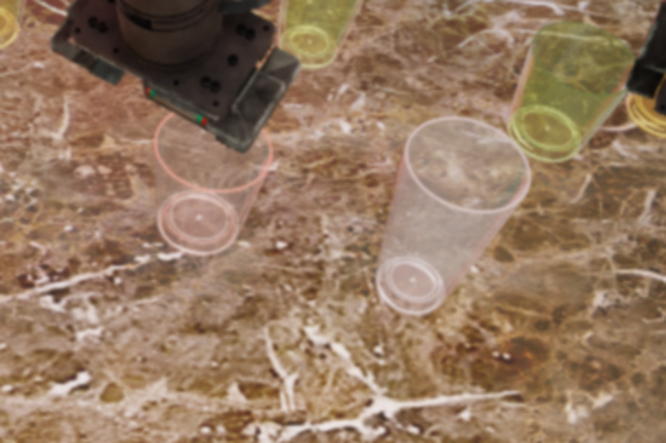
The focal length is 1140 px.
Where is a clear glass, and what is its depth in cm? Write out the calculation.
Pixel: (479, 171)
Edges: (375, 288), (495, 128)
Size in pixels = √((495 - 375)² + (288 - 128)²) = 200 px
Real size ≈ 14.5 cm
Depth = focal length × real size / size in pixels = 1140 × 14.5 / 200 = 82.7 cm
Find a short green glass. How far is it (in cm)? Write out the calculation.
Pixel: (592, 63)
Edges: (549, 163), (592, 26)
Size in pixels = √((592 - 549)² + (163 - 26)²) = 144 px
Real size ≈ 11.4 cm
Depth = focal length × real size / size in pixels = 1140 × 11.4 / 144 = 90.2 cm
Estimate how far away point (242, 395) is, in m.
0.784
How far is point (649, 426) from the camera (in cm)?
80.7
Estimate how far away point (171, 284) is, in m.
0.833
